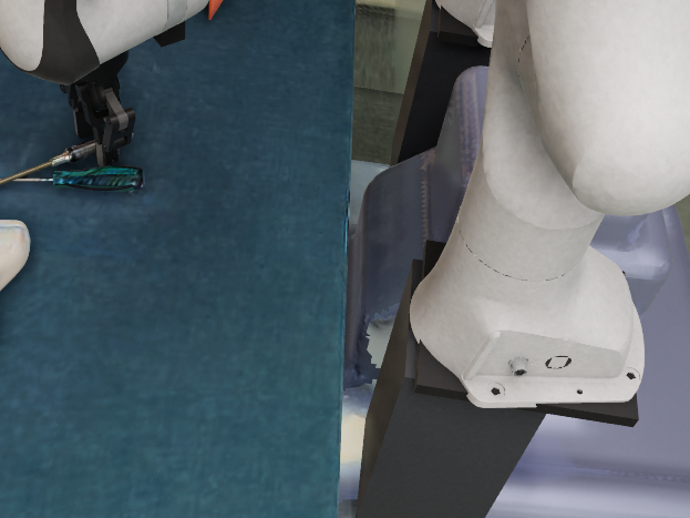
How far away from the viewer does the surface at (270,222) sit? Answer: ~1003mm
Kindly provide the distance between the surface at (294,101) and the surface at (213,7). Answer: ~169mm
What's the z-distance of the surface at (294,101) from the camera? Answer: ~1115mm
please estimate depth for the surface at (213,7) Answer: ~1177mm
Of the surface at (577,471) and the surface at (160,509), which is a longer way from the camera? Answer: the surface at (577,471)
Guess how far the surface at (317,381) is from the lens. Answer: ~896mm
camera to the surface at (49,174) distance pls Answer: ~1004mm
